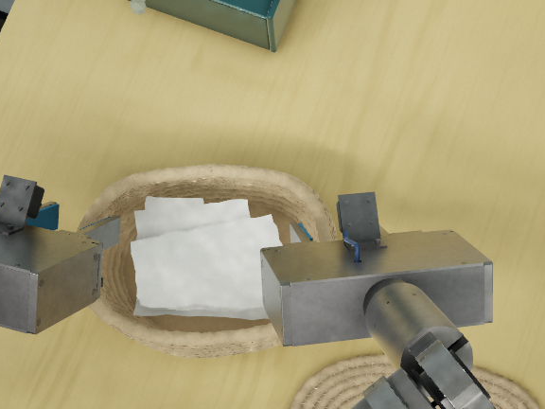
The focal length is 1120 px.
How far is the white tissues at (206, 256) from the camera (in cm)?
92.2
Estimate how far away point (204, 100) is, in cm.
101.5
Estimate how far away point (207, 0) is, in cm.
95.7
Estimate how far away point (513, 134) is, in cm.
100.7
